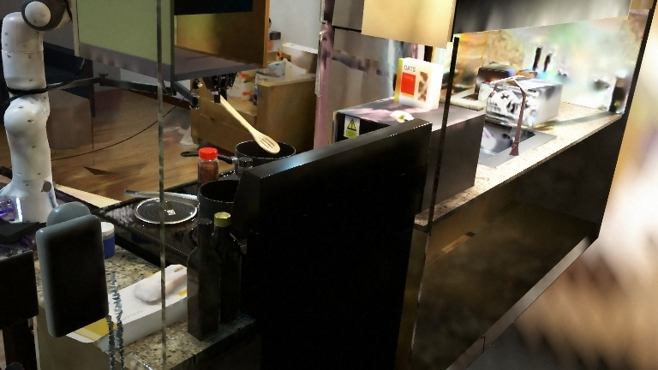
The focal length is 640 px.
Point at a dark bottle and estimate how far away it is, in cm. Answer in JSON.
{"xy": [202, 319], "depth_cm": 136.2}
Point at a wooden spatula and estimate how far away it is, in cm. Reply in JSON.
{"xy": [257, 136], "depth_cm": 190.7}
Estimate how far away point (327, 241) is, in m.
1.648
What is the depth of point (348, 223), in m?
1.705
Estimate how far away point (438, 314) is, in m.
2.950
